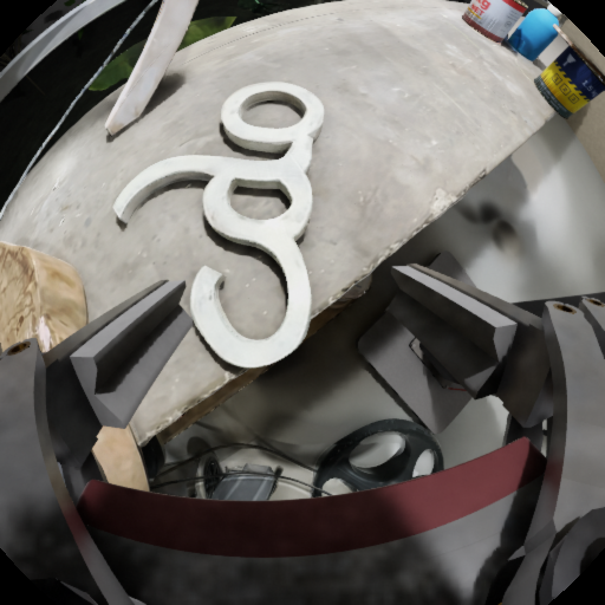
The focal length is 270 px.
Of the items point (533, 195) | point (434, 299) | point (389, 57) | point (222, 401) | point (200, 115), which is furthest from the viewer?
point (533, 195)

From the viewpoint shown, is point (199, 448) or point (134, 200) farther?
point (199, 448)

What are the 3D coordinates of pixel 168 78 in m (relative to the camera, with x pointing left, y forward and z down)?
(0.163, 0.216, -0.272)

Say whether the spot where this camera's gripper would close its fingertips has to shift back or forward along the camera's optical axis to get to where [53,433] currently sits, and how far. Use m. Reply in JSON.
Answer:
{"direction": "back", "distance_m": 0.088}

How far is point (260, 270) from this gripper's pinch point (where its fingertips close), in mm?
93

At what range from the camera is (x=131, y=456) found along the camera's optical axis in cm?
17.1

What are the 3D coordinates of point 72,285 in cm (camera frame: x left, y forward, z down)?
(20.0, 17.3, -1.5)

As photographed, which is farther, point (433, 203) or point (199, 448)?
point (199, 448)

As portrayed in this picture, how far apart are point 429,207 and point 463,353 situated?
203 mm

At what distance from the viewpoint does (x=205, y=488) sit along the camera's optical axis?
0.532 meters

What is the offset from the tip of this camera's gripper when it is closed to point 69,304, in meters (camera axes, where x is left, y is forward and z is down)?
(0.186, 0.043, 0.009)

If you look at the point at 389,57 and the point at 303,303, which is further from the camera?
the point at 389,57

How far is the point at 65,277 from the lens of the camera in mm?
166

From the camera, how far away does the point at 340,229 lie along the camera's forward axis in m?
0.212

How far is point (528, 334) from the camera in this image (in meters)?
0.043

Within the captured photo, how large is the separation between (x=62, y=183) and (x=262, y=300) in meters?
0.284

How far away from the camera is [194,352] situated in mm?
199

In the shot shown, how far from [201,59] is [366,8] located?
308 mm

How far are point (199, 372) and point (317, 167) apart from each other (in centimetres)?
20.0

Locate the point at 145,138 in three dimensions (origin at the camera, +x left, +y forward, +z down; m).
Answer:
(0.163, 0.209, -0.170)

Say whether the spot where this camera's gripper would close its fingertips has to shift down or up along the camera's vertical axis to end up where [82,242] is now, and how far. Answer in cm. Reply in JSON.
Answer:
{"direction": "up", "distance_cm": 5.1}

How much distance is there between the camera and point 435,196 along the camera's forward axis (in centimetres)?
22.0

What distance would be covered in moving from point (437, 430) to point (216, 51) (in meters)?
1.006

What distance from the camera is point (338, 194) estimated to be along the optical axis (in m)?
0.214

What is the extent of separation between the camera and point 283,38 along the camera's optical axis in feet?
0.751

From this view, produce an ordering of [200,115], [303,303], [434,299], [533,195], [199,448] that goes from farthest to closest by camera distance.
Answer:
[533,195] → [199,448] → [200,115] → [303,303] → [434,299]

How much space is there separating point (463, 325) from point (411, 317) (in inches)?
1.19
